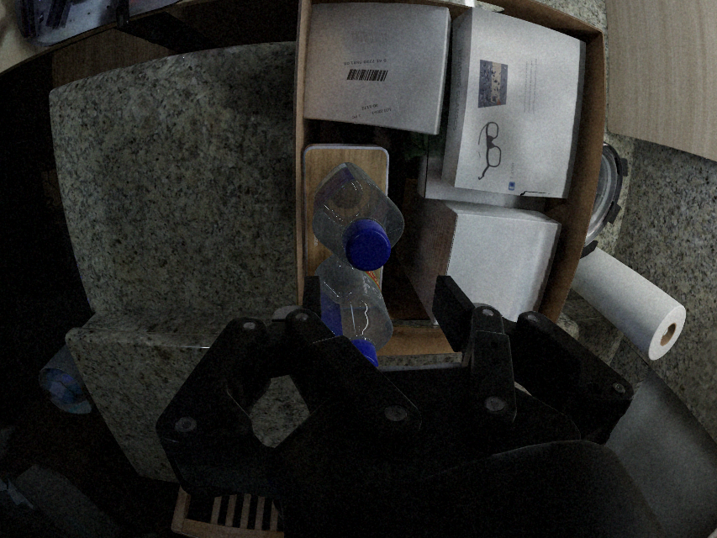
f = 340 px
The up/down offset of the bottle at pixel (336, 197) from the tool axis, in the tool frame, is 2.7 centimeters up.
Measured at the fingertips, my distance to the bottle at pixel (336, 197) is 10.3 centimeters.
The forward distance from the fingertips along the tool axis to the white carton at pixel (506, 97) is 16.7 centimeters.
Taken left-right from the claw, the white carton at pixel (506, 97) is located 16.2 centimeters to the right.
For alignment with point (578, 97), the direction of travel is right.
